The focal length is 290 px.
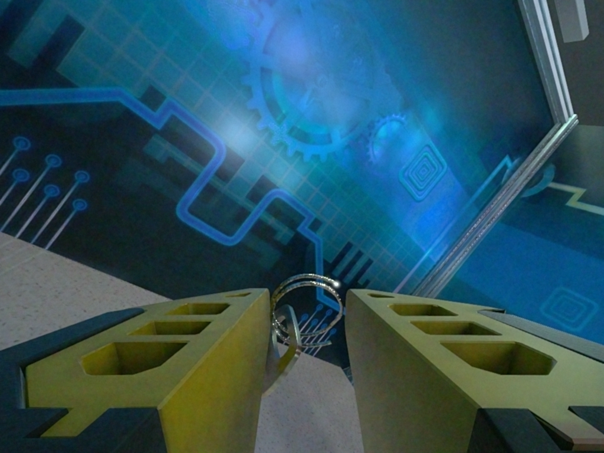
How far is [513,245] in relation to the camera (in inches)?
29.31

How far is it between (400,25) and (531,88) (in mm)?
438

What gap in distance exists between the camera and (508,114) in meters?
0.729

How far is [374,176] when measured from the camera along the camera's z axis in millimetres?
635

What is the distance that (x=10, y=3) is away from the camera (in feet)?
1.096

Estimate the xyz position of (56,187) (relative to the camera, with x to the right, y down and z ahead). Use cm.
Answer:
(-34.9, -5.6, 41.4)

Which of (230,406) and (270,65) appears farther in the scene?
(270,65)

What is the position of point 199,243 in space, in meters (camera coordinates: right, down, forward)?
(-0.188, 0.031, 0.530)

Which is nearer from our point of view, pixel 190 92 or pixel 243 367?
pixel 243 367

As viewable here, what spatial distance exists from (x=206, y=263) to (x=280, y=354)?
27.4 cm

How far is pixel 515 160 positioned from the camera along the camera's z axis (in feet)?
2.630

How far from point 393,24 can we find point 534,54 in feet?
1.312

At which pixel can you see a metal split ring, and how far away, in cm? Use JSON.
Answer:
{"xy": [341, 302], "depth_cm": 8.1}

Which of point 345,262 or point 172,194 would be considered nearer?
point 172,194

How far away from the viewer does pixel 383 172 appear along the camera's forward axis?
64.1 centimetres

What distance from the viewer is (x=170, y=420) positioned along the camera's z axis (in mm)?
26

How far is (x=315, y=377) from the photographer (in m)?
0.673

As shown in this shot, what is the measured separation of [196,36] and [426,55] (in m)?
0.437
